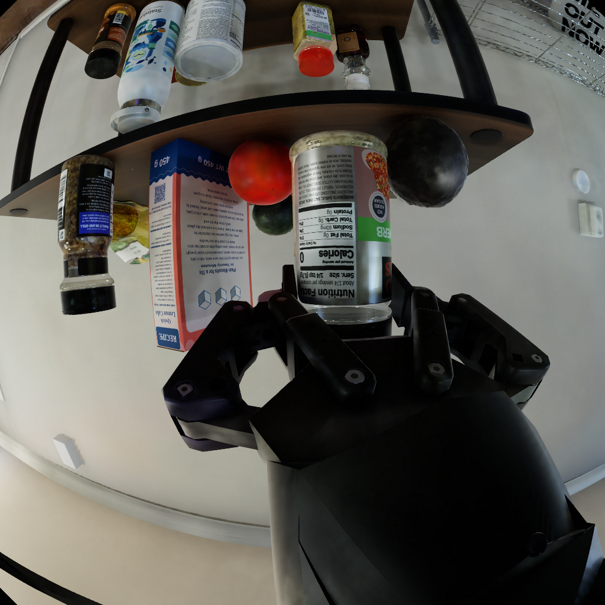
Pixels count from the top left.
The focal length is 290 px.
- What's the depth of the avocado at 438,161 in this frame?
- 0.141 m
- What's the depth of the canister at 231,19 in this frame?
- 0.261 m
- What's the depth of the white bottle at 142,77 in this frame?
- 0.247 m
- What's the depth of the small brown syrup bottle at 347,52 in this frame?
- 0.362 m
